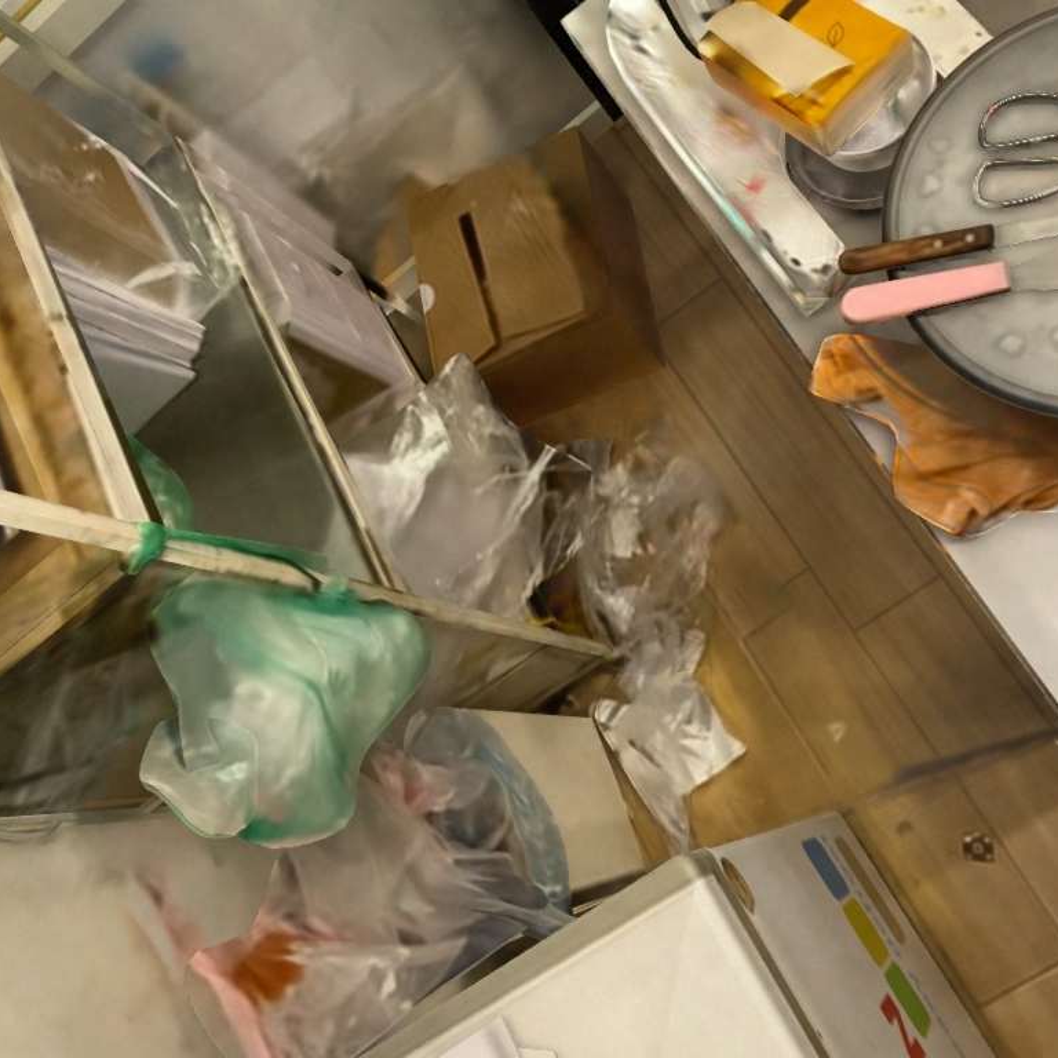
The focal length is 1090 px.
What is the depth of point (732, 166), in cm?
94.2
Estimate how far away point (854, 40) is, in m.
0.812
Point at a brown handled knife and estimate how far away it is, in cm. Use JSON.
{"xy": [1009, 233], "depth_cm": 75.7}
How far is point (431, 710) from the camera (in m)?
1.297
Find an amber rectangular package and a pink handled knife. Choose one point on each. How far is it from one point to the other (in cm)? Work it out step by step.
Amber rectangular package: pixel (835, 80), depth ≈ 81.2 cm
Pink handled knife: pixel (995, 280), depth ≈ 74.6 cm
Offset across the image ≈ 18.9 cm
Depth offset = 81.2 − 74.6 = 6.6 cm
Total distance = √(offset across the image² + depth offset²) = √(18.9² + 6.6²) = 20.0 cm
